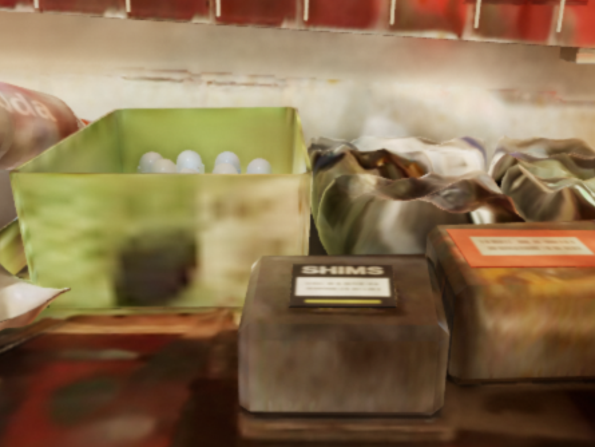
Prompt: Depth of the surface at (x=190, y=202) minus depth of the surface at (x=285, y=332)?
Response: 7.2 cm

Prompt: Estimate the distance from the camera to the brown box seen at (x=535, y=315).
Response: 23.7 cm

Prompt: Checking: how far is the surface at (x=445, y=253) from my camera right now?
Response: 26.9 cm

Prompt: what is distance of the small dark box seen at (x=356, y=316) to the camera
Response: 22.4 cm

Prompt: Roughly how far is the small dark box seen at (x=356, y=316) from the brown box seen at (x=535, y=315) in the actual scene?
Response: 6.7 cm

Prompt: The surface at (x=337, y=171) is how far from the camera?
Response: 38.4 cm

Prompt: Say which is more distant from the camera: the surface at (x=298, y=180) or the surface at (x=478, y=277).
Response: the surface at (x=298, y=180)

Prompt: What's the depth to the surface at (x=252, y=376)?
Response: 22.1 cm

